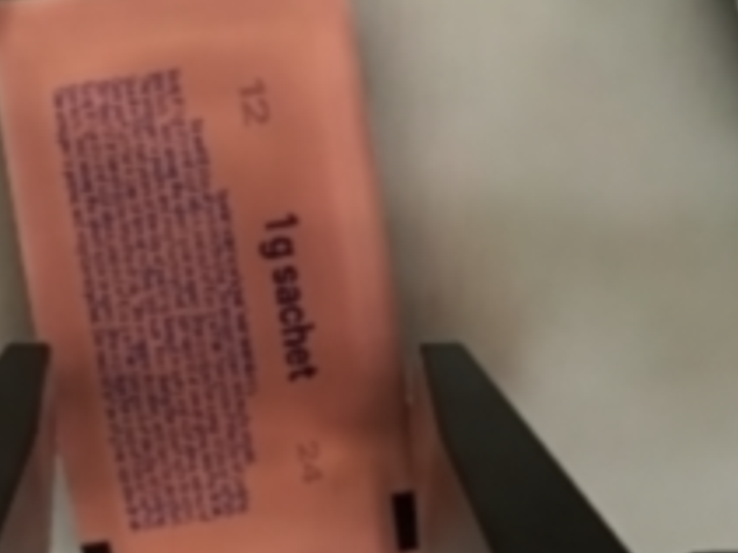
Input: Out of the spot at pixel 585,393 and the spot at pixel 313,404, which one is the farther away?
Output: the spot at pixel 585,393
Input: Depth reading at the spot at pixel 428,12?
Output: about 7 in
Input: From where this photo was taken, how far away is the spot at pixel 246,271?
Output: about 6 in
